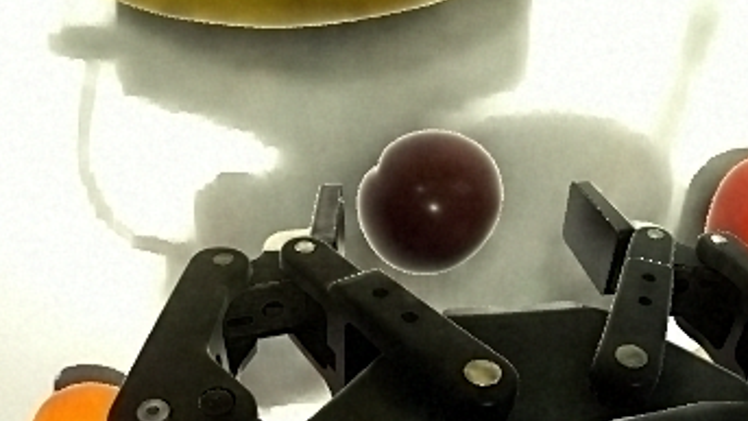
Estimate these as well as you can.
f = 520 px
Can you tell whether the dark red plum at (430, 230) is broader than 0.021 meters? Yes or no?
yes
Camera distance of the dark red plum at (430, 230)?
Maybe 0.153 meters.
